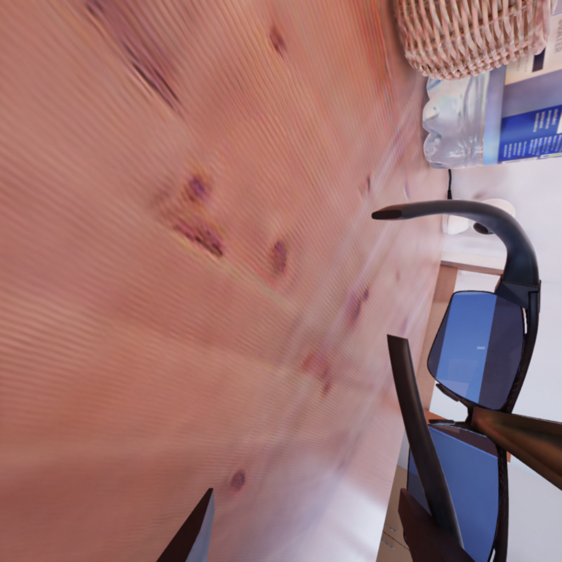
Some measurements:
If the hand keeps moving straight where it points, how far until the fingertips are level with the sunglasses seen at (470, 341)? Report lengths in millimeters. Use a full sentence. Looking down the gripper's axis, the fingertips are behind the sunglasses seen at (470, 341) by 72 millimeters.
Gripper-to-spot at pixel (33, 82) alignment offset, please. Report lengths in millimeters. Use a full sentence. The lateral and vertical move bringing the gripper in line with the spot at pixel (33, 82) is 78 millimeters to the left and 137 millimeters up.
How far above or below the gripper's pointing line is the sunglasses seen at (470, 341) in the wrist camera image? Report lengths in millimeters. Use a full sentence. The vertical component of the sunglasses seen at (470, 341)'s offset from the gripper axis, in the wrist image, is 29 millimeters up.
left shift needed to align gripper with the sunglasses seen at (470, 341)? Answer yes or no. No
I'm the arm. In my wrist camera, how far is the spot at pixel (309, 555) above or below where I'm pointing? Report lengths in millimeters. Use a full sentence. In the end effector frame, the vertical misalignment between the approach axis and the spot at pixel (309, 555) is 225 millimeters down.
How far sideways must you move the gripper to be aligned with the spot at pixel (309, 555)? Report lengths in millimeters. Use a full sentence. The left/right displacement of the spot at pixel (309, 555) relative to the tool tip is 19 millimeters to the right.
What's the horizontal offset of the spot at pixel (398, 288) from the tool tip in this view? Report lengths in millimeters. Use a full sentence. The lateral shift required before the jaws line up with the spot at pixel (398, 288) is 159 millimeters to the right.
